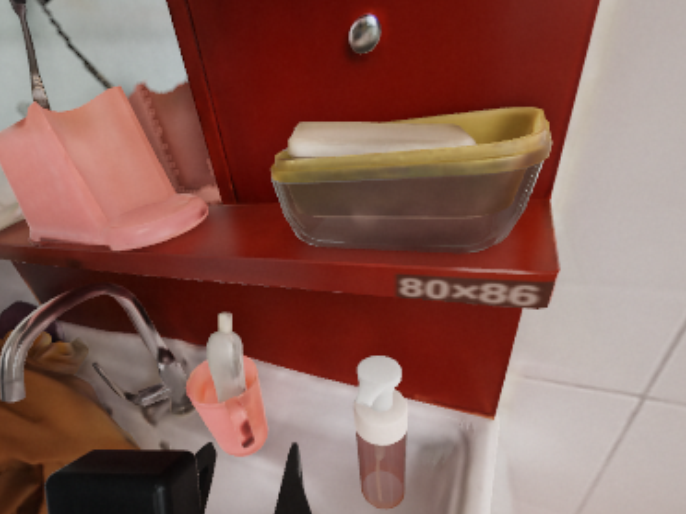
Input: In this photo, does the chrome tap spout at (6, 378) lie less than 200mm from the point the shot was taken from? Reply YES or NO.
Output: NO
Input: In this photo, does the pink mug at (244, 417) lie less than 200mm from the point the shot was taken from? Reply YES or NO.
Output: NO
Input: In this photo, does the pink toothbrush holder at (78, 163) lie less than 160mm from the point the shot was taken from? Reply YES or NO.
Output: NO
